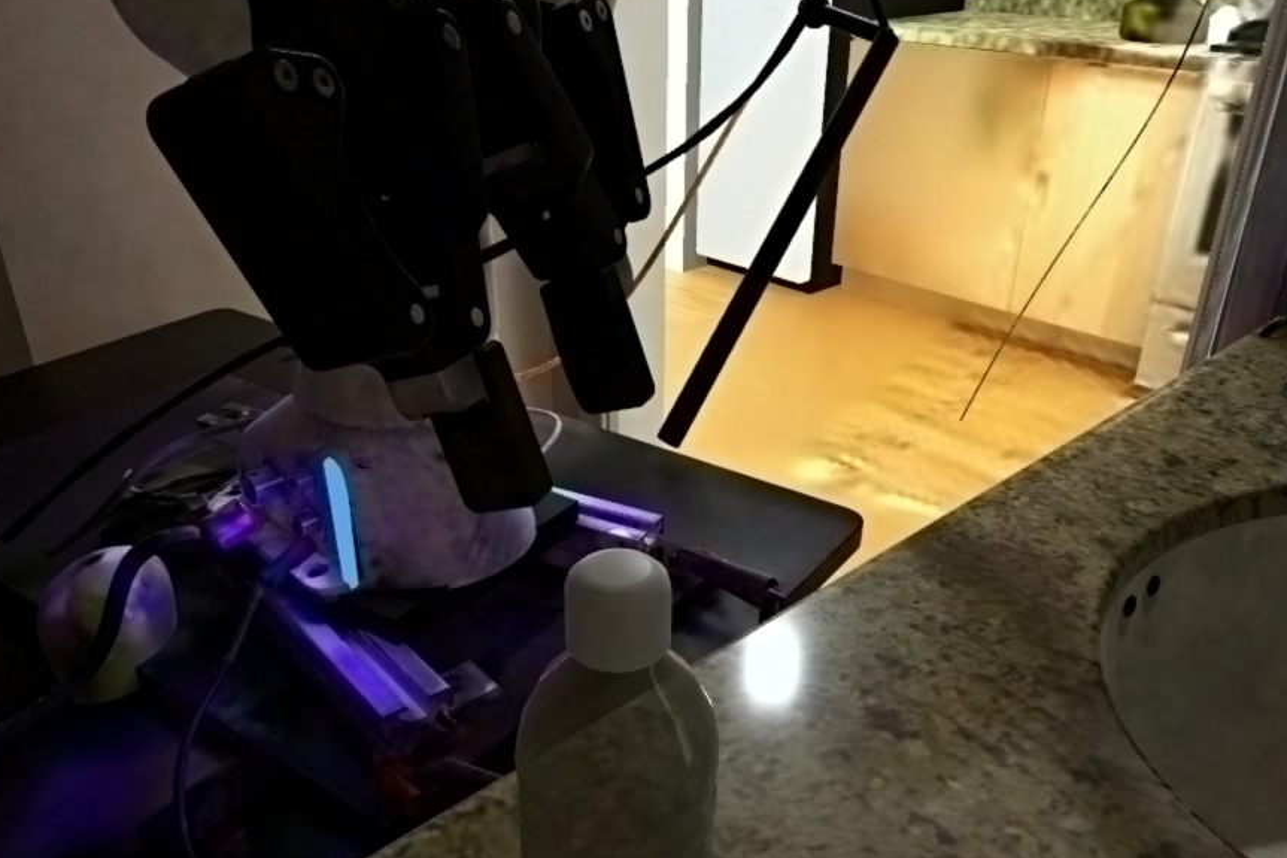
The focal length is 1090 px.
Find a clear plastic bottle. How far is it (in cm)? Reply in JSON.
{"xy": [613, 763], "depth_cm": 28.6}
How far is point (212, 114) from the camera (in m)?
0.188
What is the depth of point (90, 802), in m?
0.597
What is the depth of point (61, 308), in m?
1.230
